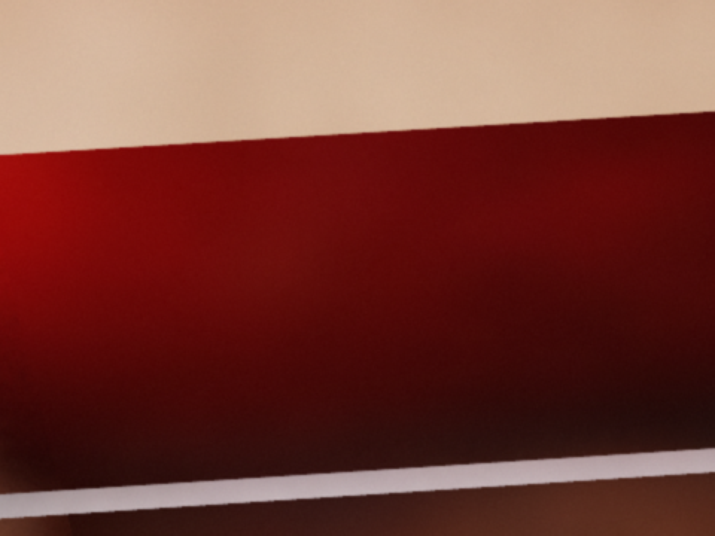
Q1. Distance of pixel (301, 49) from the lens? (in centimeters) Roughly is fine. Digits only.
A1. 106

Q2. So how far away from us is pixel (246, 40) in this picture? (in centimeters) Roughly is fine. Digits only.
A2. 105

Q3. Roughly how far is pixel (26, 125) from pixel (301, 49) in the actual scene? (in centimeters) Roughly is fine. Digits only.
A3. 20

Q4. does pixel (26, 125) sit further than 200 centimetres away from the lens
(Y/N)
A4. N

Q5. Would you say pixel (590, 116) sits under 90 centimetres away from the camera? (Y/N)
A5. N

Q6. Let me check the distance from pixel (590, 116) to pixel (253, 66). (in centimeters) Roughly is fine. Digits only.
A6. 24

